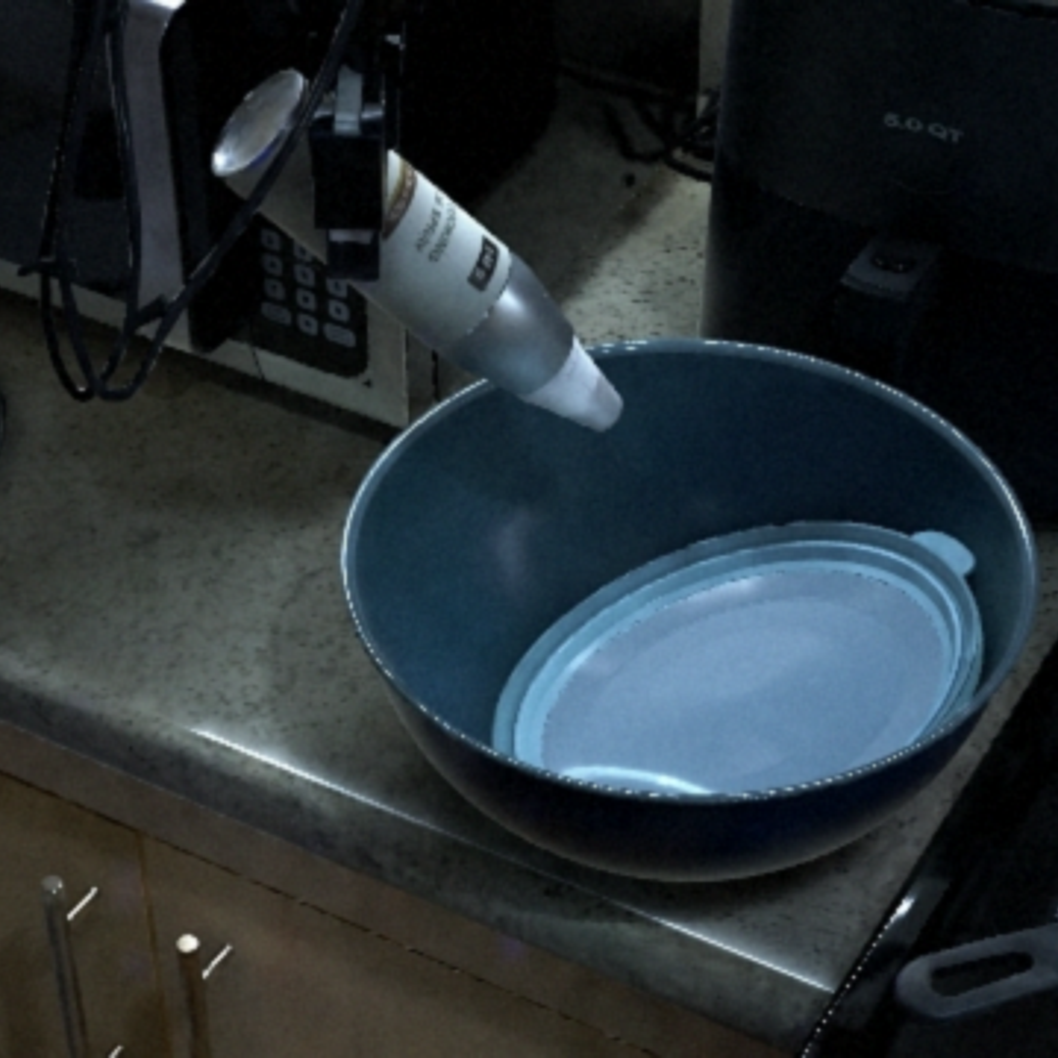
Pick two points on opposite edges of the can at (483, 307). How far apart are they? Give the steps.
Actual size ≈ 5.2 cm
Edges: (441, 357), (522, 261)
Size in pixels = √((522 − 441)² + (357 − 261)²) = 126 px
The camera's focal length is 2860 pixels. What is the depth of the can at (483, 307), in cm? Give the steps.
Distance = focal length × actual size ÷ size in pixels = 2860 × 5.2 ÷ 126 = 118.0 cm
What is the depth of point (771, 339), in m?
1.419
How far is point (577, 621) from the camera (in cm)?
134.0
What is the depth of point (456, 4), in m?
1.346
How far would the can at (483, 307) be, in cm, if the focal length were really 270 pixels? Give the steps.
Distance = focal length × actual size ÷ size in pixels = 270 × 5.2 ÷ 126 = 11.1 cm
